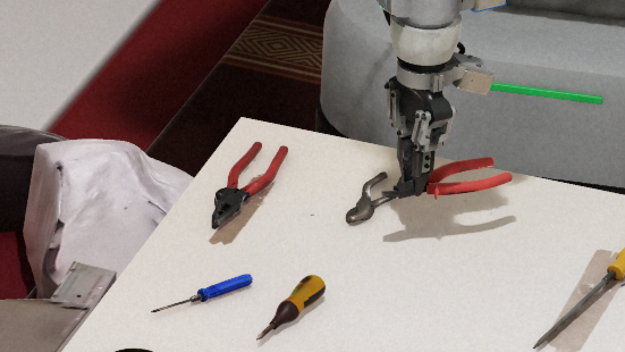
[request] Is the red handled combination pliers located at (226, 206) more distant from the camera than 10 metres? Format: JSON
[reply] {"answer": false}
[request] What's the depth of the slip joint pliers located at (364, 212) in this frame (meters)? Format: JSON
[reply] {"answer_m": 4.49}
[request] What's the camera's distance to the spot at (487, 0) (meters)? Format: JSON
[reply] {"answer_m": 4.33}
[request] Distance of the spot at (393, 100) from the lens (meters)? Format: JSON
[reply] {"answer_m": 4.39}
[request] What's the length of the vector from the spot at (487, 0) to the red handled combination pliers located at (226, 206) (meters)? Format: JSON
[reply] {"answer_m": 0.39}
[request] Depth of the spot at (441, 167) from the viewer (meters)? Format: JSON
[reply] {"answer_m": 4.46}
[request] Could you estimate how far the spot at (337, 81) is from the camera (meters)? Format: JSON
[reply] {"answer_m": 5.03}
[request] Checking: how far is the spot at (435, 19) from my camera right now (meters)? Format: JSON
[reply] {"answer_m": 4.29}
